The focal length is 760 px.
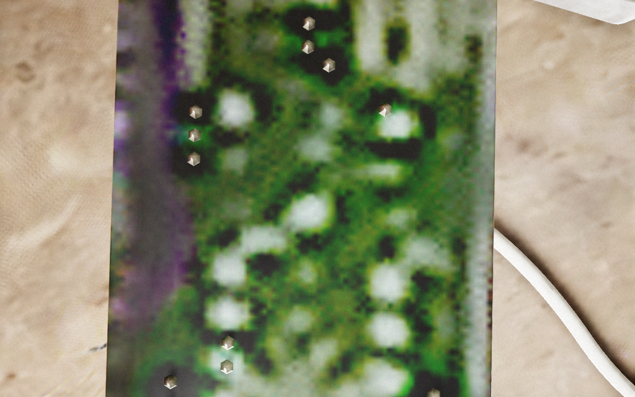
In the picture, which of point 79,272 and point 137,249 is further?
point 79,272

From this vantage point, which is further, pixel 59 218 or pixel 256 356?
pixel 59 218

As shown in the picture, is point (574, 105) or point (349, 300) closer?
point (349, 300)

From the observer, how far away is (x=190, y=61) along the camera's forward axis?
3.29 inches

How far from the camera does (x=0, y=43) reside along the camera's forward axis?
0.353m

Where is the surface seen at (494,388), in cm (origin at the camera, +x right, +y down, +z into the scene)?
(8.2, 8.8, 35.0)

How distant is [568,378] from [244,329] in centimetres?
30.2

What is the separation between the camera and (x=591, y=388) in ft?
1.147

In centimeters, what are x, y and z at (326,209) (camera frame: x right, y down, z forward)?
(0.1, 0.1, 8.3)

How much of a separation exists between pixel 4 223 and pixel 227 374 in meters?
0.304

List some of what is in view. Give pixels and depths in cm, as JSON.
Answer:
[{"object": "white power cord", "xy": [595, 355], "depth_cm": 34.2}]

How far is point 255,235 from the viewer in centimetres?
8.3

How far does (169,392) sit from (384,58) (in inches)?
1.71

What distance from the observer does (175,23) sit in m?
0.084

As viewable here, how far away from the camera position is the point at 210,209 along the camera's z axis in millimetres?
83

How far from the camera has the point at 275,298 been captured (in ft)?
0.271

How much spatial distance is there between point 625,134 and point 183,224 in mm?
310

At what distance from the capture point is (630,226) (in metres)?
0.349
